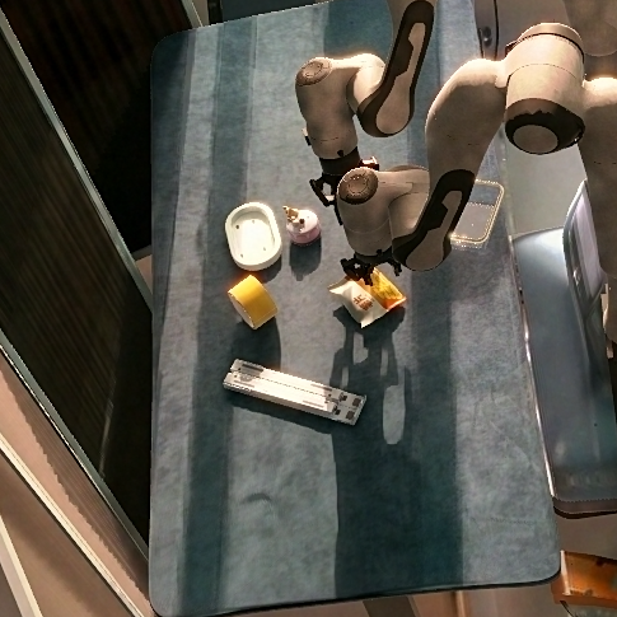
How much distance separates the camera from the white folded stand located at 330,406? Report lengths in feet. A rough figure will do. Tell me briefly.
Approximately 10 feet.

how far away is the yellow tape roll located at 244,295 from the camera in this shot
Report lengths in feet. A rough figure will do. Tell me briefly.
About 10 feet from the camera.

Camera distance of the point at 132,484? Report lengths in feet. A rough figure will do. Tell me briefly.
It's 11 feet away.

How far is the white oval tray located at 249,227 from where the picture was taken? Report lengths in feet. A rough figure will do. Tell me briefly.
I'd estimate 11 feet.

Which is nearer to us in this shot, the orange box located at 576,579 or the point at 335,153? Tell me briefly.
Closer: the point at 335,153

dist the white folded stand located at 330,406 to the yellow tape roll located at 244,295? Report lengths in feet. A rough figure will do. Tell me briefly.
I get 1 foot.

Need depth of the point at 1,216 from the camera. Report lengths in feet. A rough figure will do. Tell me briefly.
Around 9 feet.

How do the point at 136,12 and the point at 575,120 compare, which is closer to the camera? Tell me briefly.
The point at 575,120 is closest.

